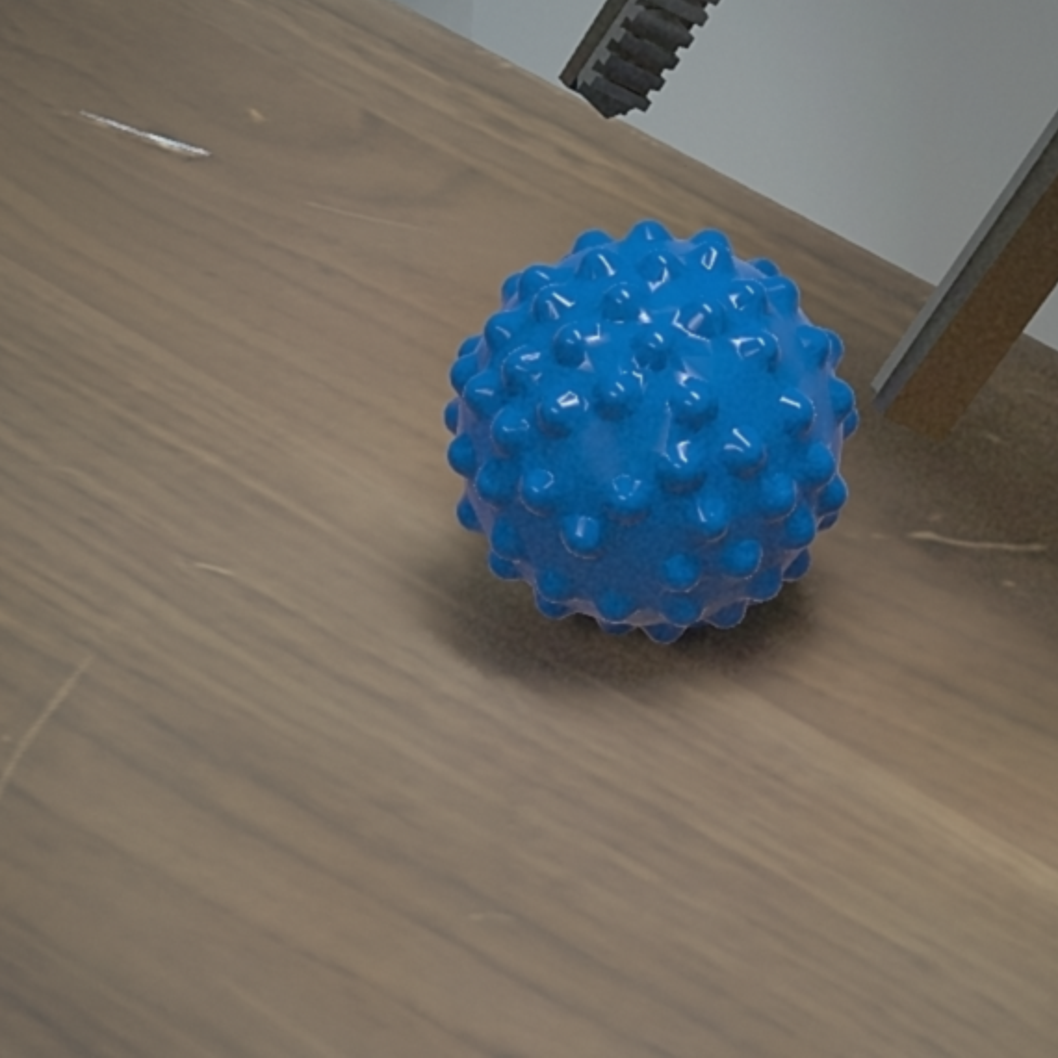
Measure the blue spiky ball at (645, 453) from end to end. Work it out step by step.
Actual size ≈ 6.0 cm
Opposite edges: (618, 634), (678, 239)
Apparent size = √((678 − 618)² + (634 − 239)²) = 400 px
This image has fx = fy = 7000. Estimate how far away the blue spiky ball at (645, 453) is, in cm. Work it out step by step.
Depth = focal length × actual size / apparent size = 7000 × 6.0 / 400 = 105.0 cm
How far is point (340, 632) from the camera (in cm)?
105.4
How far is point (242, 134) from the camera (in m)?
1.18
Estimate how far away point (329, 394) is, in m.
1.11
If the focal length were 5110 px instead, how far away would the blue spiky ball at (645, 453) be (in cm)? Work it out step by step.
Depth = focal length × actual size / apparent size = 5110 × 6.0 / 400 = 76.7 cm
